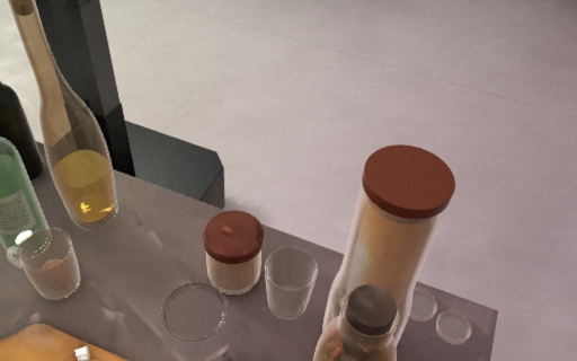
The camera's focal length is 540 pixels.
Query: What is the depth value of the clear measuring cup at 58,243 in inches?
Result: 32.6 inches.
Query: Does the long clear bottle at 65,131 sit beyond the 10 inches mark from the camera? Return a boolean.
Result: True
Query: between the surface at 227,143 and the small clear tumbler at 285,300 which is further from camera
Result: The surface at 227,143.
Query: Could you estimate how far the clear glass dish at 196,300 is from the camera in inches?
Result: 32.9 inches.
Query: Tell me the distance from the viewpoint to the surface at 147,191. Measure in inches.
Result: 39.0 inches.
